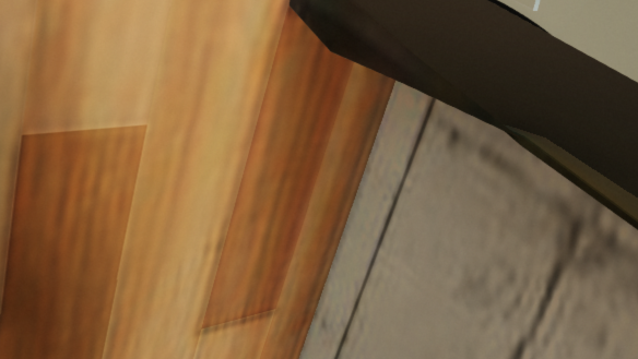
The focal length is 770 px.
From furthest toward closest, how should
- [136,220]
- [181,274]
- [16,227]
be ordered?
[181,274]
[136,220]
[16,227]

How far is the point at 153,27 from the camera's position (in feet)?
0.53

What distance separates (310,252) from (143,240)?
63 mm

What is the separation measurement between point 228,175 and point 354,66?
4.5cm

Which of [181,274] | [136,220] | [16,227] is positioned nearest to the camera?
[16,227]

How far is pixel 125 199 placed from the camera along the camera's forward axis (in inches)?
7.24

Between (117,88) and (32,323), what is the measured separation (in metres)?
0.07

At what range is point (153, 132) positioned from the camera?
0.18 m

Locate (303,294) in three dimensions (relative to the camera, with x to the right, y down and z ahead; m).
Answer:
(-0.005, 0.037, 0.253)

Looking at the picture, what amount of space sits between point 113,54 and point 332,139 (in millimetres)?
77

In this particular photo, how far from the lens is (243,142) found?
0.648ft

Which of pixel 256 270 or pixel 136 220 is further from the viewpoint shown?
pixel 256 270

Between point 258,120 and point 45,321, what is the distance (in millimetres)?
73

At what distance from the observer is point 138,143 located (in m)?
0.18

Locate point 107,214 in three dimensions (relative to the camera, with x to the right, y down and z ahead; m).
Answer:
(-0.051, 0.008, 0.183)

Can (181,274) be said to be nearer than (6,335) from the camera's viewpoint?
No

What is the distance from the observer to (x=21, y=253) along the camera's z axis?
0.17 metres

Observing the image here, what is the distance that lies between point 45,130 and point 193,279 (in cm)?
7.2

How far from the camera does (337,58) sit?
20.1 centimetres

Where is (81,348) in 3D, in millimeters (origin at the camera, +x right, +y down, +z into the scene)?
(-63, 45, 204)

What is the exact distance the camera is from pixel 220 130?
0.19 metres

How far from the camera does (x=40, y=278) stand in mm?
182

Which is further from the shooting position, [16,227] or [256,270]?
[256,270]
